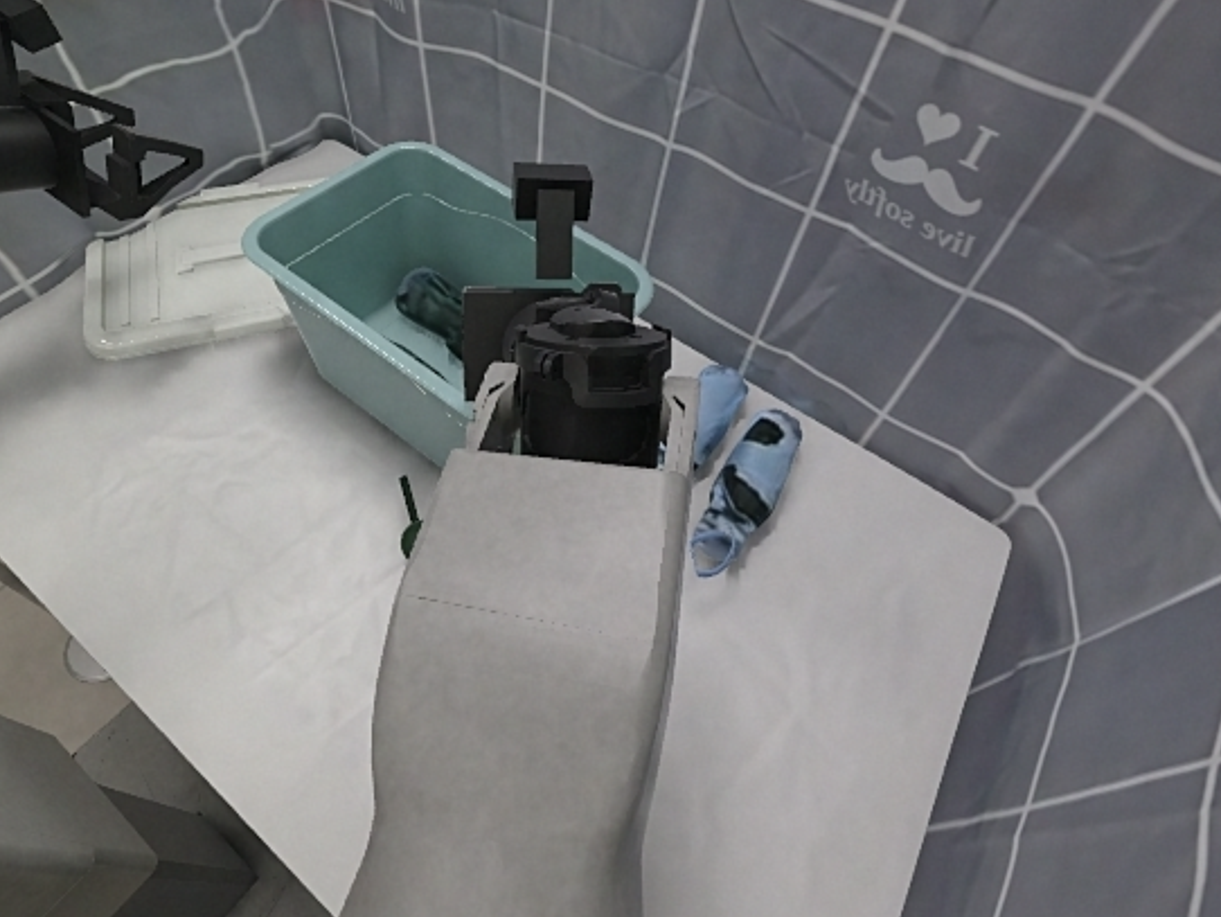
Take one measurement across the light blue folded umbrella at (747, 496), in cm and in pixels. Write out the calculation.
Actual size ≈ 5.9 cm
Endpoints: (714, 480), (772, 509)
Size in the image = sqrt((772 - 714)^2 + (509 - 480)^2) = 65 px
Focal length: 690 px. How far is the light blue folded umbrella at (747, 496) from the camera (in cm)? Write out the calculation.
Depth = focal length * actual size / size in the image = 690 * 5.9 / 65 = 62.6 cm
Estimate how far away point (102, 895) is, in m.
0.51
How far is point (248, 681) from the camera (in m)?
0.54
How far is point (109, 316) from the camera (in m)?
0.73
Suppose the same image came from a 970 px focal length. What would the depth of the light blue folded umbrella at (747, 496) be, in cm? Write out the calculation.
Depth = focal length * actual size / size in the image = 970 * 5.9 / 65 = 88.0 cm
